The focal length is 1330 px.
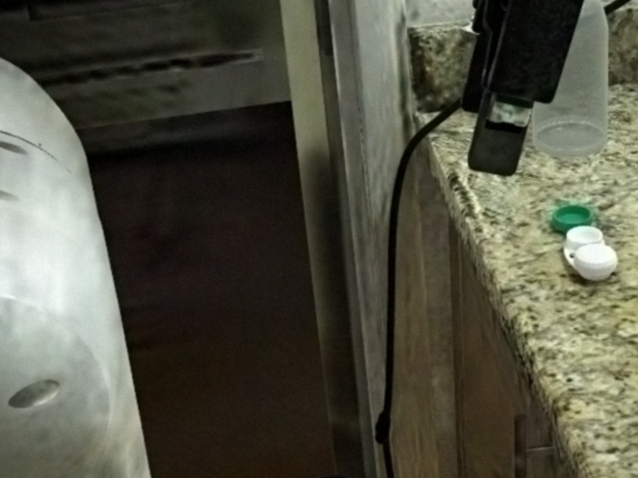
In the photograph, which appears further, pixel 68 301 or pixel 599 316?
pixel 599 316

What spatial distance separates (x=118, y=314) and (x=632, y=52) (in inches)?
35.44

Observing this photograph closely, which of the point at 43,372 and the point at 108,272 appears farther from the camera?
the point at 108,272

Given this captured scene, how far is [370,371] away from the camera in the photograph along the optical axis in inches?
58.20

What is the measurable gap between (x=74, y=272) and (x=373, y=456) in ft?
4.332

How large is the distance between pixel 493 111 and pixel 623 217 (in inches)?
20.49

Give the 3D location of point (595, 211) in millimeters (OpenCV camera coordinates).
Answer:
(223, -23, 1065)

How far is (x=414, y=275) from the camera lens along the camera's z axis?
4.463 feet

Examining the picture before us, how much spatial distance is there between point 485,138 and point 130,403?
19.5 cm

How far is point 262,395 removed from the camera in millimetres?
2438

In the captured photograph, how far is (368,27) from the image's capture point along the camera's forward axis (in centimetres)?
122.8

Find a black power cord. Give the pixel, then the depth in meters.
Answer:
(382, 428), 1.355 meters

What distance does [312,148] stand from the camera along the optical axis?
1.491 metres

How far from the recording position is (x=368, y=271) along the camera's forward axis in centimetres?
141.7

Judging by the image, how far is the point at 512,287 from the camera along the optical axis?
0.976 m

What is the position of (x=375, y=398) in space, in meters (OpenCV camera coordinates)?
(0.064, 0.180, 1.497)

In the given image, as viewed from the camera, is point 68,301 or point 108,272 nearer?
point 68,301

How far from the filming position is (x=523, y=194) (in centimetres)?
110.2
